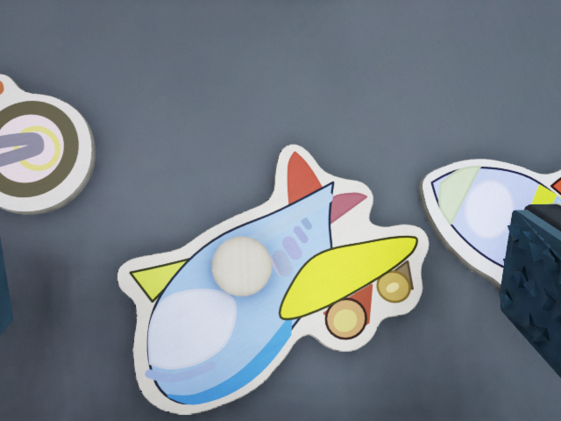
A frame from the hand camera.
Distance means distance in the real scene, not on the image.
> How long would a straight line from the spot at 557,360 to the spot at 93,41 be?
131 mm
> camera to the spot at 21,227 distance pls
137 mm
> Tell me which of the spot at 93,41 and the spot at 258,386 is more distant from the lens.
the spot at 93,41
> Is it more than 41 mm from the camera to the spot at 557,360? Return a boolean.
true
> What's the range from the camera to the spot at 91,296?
134 mm
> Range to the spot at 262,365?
130 mm
